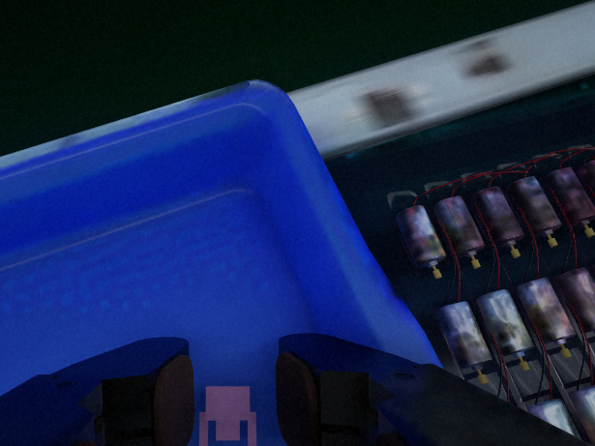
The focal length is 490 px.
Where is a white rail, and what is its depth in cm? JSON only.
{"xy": [445, 85], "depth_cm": 25.3}
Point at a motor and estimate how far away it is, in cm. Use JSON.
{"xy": [581, 281], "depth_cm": 18.4}
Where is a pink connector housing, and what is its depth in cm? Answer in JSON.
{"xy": [232, 406], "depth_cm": 18.0}
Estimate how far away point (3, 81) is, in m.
0.257
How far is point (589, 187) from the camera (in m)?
0.202
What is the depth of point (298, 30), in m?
0.270
